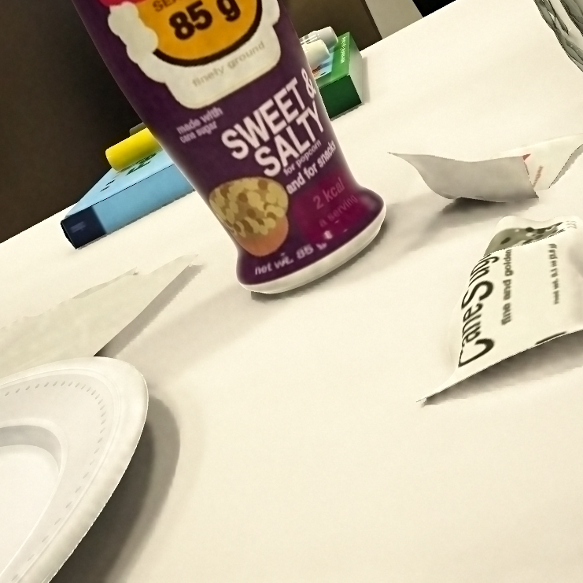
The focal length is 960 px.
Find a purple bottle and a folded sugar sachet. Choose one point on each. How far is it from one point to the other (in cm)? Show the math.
Purple bottle: pixel (238, 156), depth ≈ 25.0 cm
Folded sugar sachet: pixel (536, 162), depth ≈ 25.0 cm
Difference in the image plane ≈ 7.8 cm
Depth difference = 25.0 - 25.0 = 0.0 cm
Distance = √(difference in the image plane² + depth difference²) = √(7.8² + 0.0²) = 7.8 cm
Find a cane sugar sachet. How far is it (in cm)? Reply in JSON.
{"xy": [523, 306], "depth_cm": 16.8}
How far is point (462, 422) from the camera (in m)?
0.161
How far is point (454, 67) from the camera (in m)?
0.439
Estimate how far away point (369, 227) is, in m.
0.264
